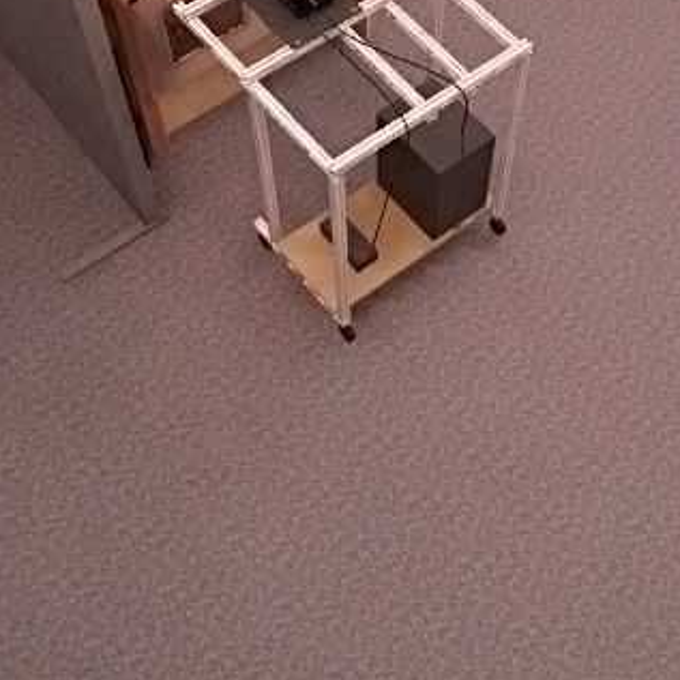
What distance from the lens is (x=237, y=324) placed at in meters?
2.497

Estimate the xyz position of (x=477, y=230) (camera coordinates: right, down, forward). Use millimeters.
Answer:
(321, -254, 2587)

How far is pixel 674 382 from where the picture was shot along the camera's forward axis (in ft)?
7.877

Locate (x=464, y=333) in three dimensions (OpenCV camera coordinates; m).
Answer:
(0.276, -0.014, 2.470)

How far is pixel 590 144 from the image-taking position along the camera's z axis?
2.688 m

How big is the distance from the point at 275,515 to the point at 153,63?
0.995 meters

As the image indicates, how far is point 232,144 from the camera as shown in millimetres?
2716

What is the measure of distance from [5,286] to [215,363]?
515 mm

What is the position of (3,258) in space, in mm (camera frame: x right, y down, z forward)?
(-756, -187, 2590)

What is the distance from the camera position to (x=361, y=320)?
2492mm

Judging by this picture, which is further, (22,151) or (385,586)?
(22,151)

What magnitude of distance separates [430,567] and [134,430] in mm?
675

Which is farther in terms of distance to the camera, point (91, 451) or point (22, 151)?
point (22, 151)

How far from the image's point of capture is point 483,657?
2166 millimetres

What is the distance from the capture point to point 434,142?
7.466ft

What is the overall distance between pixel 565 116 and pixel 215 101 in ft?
2.847

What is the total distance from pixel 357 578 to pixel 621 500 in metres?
0.557

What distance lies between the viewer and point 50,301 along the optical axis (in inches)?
99.89

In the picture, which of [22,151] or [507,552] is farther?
[22,151]

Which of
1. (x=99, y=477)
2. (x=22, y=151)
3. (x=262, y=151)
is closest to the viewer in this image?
(x=262, y=151)

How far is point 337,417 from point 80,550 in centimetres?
56.9

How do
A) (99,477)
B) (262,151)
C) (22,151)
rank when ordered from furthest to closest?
1. (22,151)
2. (99,477)
3. (262,151)

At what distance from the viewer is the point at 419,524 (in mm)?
2284
